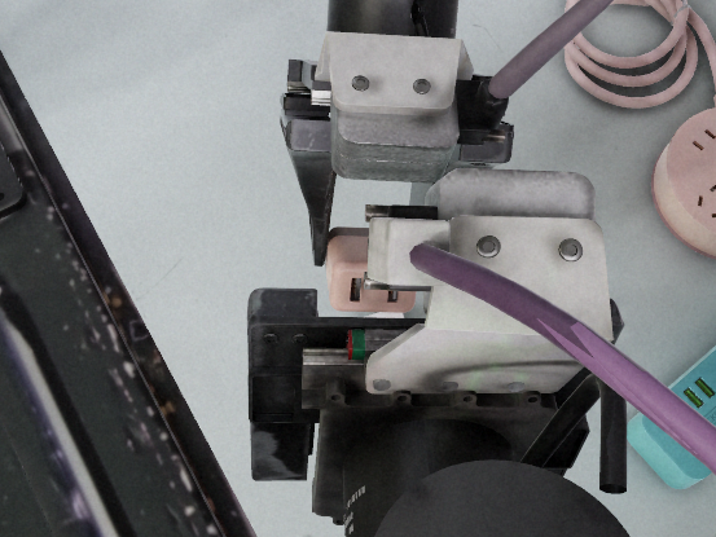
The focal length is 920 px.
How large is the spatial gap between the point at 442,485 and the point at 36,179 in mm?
490

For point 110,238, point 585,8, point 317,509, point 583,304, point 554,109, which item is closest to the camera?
point 583,304

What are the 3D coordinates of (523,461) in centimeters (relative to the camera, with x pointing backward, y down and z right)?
(-23.2, 4.9, 4.2)

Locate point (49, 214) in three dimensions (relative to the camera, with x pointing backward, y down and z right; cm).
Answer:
(-60.4, -3.6, -20.3)

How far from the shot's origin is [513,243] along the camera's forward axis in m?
0.23

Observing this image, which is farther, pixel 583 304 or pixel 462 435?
pixel 462 435

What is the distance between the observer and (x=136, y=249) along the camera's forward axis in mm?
599

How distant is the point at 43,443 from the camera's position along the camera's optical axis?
0.55m

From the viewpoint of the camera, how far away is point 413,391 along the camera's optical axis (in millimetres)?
275

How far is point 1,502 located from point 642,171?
1.508 ft

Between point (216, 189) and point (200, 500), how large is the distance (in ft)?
0.67

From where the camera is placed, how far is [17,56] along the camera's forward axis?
653 mm

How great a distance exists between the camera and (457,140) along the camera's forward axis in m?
0.32

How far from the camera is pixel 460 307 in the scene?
232 mm

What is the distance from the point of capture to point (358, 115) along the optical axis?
309mm

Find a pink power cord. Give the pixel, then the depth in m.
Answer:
[697,25], 0.652 m

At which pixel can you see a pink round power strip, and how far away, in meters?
(714, 194), 0.585 meters

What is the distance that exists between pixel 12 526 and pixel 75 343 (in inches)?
4.44

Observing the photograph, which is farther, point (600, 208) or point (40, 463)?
point (600, 208)
